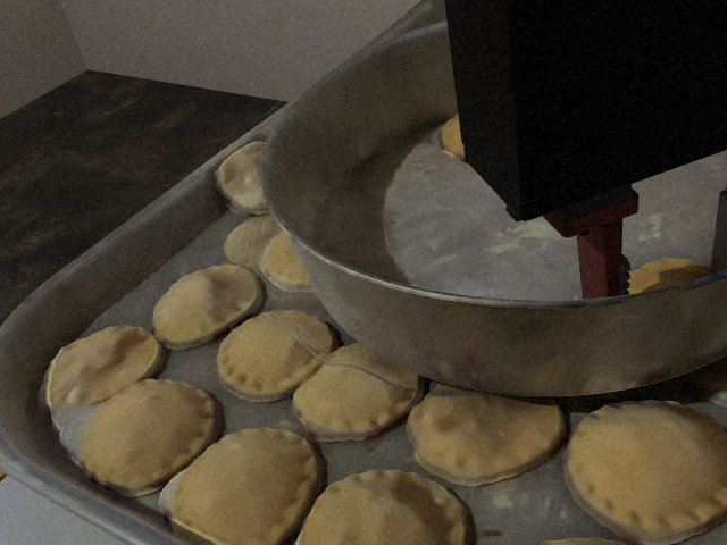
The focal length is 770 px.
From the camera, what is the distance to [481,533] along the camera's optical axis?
261mm

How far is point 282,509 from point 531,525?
8.6cm

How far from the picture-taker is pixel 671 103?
0.220 meters

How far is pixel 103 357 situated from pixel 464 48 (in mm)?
216

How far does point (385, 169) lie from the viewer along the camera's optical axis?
42.7cm

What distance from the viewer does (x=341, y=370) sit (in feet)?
1.036

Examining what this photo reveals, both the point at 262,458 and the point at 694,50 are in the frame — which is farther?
the point at 262,458

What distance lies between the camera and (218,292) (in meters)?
0.372

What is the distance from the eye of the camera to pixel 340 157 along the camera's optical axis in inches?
16.60

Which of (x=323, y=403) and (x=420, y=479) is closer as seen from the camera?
(x=420, y=479)

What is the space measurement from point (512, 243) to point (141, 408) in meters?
0.179

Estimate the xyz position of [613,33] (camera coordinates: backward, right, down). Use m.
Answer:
(-0.201, 0.065, -0.062)

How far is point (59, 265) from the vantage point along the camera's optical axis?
193.3 centimetres

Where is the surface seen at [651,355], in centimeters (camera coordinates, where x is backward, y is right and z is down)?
(-26.5, 9.9, 2.9)

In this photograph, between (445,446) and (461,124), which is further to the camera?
(445,446)

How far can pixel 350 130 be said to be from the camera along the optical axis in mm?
425

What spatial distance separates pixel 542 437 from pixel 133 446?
15.8 cm
